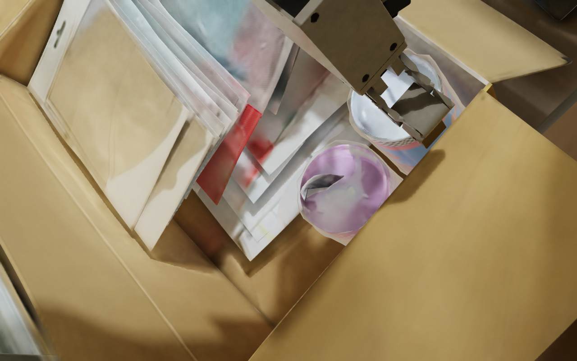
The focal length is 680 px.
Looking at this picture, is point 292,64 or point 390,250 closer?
point 390,250

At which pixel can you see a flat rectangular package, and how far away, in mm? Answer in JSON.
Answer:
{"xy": [111, 51], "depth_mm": 600}

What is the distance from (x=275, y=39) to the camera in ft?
1.804

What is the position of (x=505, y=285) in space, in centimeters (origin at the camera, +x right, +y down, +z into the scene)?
(12.4, 6.0, 38.6)

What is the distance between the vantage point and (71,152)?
655 mm

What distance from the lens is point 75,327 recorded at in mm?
428

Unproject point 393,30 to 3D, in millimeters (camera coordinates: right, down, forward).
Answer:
(57, -81, 366)

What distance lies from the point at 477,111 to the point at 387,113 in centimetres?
6.1

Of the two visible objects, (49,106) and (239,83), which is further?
(49,106)

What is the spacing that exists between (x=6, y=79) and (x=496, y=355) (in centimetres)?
52.3

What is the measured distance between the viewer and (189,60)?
22.71 inches

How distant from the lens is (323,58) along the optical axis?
365 mm

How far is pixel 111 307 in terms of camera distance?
18.46 inches

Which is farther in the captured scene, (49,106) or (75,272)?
(49,106)

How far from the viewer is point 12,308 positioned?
0.428 m

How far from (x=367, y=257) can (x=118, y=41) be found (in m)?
0.306

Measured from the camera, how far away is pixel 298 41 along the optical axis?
395mm

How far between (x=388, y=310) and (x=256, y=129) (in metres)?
0.256
